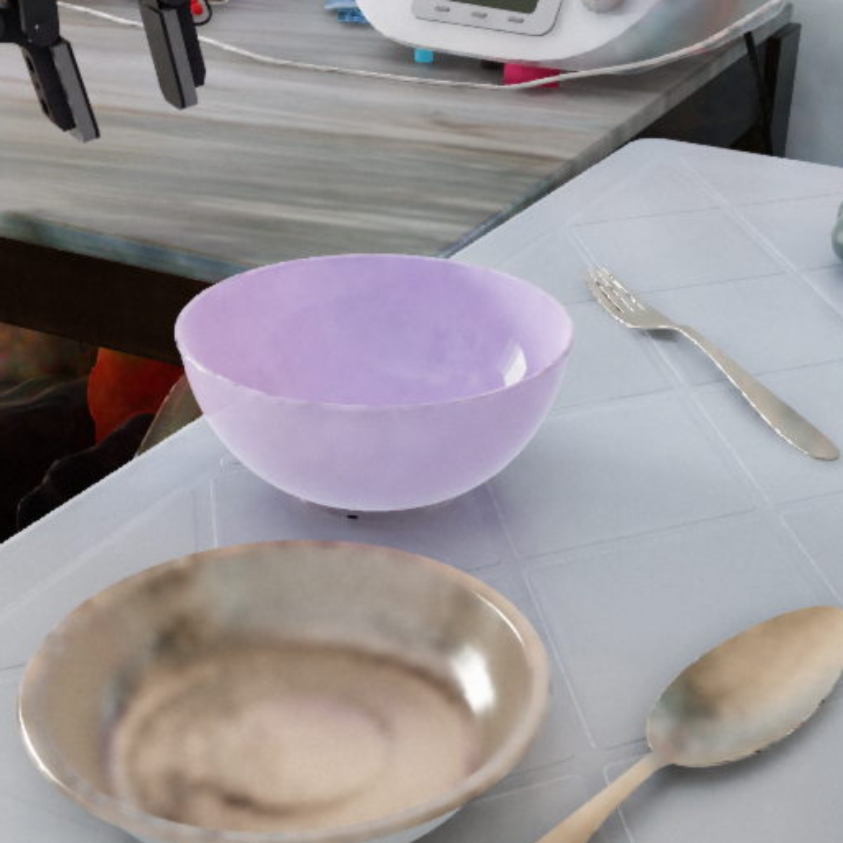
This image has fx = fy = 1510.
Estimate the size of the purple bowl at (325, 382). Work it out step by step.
Physical size ≈ 13.3 cm
Edges: (191, 386), (559, 386)
Apparent size = 559 - 191 = 368 px
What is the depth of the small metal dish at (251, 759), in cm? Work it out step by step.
Physical size ≈ 14.8 cm
Edges: (16, 707), (549, 707)
Apparent size = 549 - 16 = 533 px
Depth = focal length * physical size / apparent size = 1510 * 14.8 / 533 = 41.9 cm
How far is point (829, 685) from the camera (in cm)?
48.8
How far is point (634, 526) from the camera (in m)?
0.584
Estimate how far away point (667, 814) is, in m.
0.438
